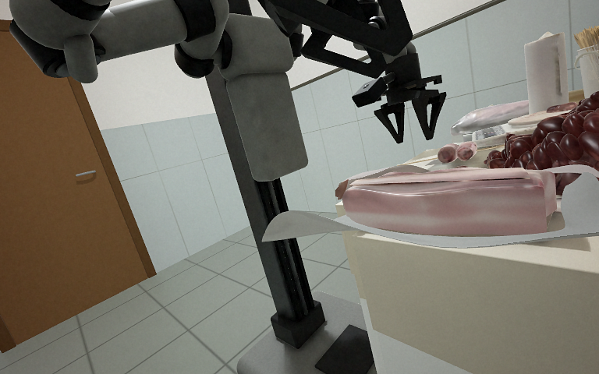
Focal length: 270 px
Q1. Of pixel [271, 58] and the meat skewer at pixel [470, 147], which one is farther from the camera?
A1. Pixel [271, 58].

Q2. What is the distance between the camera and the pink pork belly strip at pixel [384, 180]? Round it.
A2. 14 inches.

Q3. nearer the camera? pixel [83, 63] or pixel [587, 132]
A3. Pixel [587, 132].

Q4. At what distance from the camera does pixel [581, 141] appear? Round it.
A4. 12 inches.

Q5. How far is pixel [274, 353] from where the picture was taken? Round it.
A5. 37 inches.

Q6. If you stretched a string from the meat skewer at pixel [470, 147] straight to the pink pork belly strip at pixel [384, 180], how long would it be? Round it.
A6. 13 inches.

